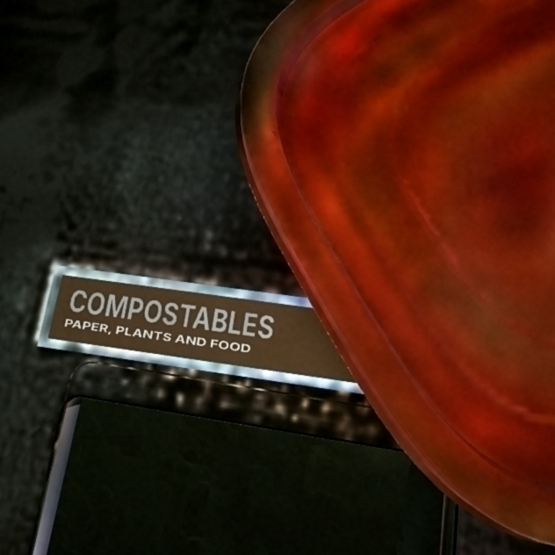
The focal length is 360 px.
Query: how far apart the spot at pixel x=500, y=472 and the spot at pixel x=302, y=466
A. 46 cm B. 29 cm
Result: A
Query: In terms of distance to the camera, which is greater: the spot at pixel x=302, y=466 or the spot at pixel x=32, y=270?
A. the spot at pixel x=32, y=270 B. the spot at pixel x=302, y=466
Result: B
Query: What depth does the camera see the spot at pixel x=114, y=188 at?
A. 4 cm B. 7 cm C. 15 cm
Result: C
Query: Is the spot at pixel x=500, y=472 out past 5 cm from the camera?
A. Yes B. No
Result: A
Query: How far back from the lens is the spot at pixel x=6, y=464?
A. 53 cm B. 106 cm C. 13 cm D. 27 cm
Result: C
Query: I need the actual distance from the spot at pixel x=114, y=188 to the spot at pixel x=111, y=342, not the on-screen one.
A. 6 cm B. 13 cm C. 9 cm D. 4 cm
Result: A
